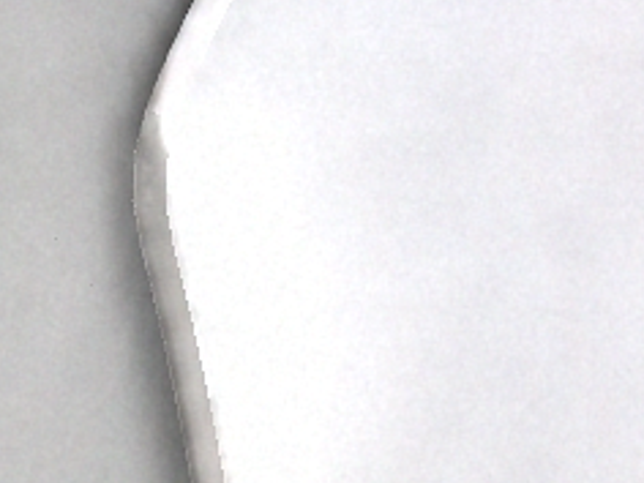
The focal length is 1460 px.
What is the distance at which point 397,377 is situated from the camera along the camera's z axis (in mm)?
247

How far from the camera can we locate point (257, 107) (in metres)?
0.239

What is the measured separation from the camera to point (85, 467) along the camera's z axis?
25.0 cm

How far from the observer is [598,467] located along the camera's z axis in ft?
0.821

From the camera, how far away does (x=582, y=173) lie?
0.803 ft

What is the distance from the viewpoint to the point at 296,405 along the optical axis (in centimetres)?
24.5

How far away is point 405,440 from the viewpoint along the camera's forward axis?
0.813 ft

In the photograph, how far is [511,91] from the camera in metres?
0.242

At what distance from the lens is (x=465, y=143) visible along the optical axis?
243mm
